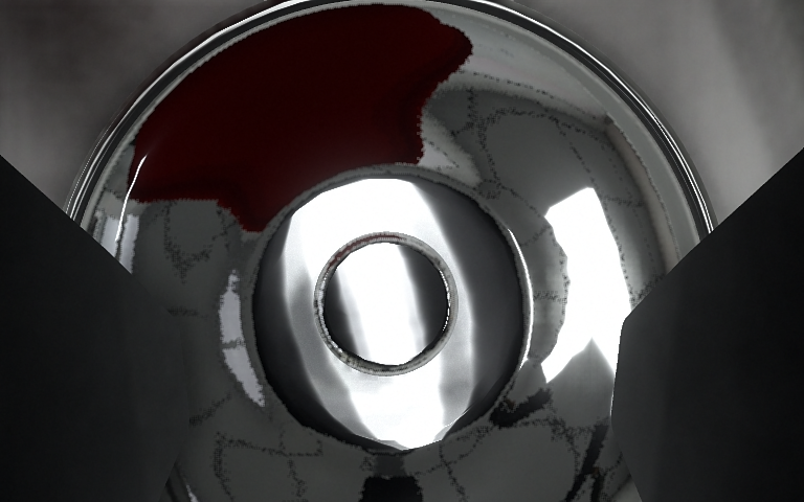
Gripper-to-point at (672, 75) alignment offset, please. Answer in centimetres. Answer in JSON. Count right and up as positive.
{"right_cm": 3.9, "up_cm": 1.9}
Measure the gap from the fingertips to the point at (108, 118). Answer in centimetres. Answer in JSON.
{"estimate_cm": 6.5}
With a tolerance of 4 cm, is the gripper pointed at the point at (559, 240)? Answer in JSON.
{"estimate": true}
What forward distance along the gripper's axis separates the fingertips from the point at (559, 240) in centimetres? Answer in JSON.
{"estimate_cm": 2.8}
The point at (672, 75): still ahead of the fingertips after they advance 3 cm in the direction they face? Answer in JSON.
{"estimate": true}
